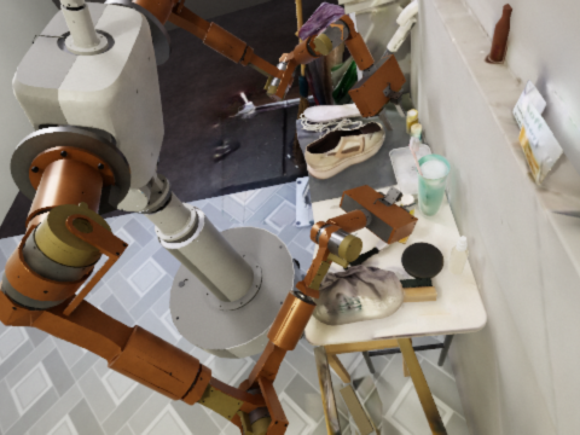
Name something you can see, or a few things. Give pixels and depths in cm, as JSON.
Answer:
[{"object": "wooden brush", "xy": [418, 294], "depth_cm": 79.0}, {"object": "black round disc", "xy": [421, 256], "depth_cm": 84.4}, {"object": "small brown bottle", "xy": [497, 41], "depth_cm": 59.4}]

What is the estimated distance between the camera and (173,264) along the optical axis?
204.1 centimetres

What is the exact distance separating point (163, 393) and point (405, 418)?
3.680ft

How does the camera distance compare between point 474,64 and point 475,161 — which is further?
point 475,161

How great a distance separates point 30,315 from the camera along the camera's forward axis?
0.46m

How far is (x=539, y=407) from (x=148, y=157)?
0.87 m

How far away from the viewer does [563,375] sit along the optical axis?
47.3 cm

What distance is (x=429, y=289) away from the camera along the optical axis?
789 mm

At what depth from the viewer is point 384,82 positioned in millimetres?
927

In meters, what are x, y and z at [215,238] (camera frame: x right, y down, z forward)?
(-0.242, 0.069, 1.170)

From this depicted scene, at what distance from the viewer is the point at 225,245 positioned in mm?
1232

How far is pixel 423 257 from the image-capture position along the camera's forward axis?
841mm

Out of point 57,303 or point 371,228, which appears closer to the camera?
point 57,303

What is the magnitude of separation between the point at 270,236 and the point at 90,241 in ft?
3.68

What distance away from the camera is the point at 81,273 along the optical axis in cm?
44.4

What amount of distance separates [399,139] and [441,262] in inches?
18.38

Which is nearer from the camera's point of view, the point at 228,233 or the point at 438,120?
the point at 438,120

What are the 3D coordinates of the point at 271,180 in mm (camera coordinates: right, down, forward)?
(-121, -245, 2346)
